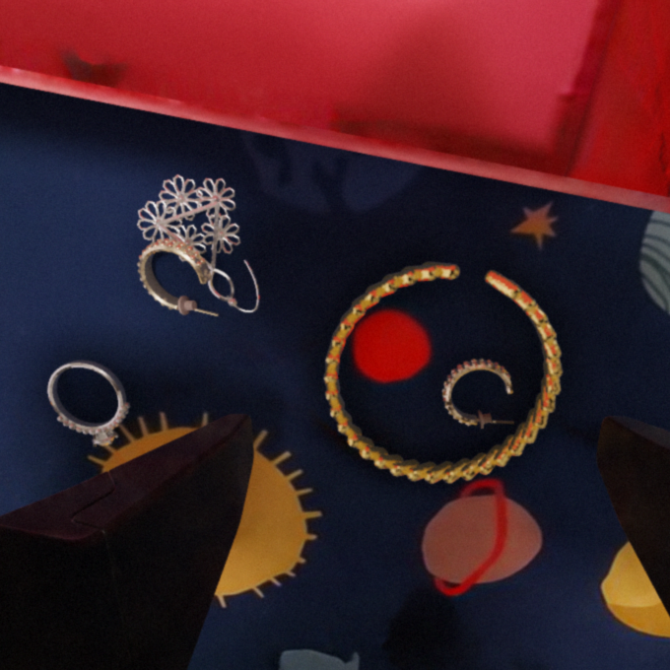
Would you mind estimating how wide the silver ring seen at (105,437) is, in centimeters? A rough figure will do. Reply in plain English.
Something like 2 cm.
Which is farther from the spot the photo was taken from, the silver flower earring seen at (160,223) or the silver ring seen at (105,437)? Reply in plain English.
The silver ring is the more distant one.
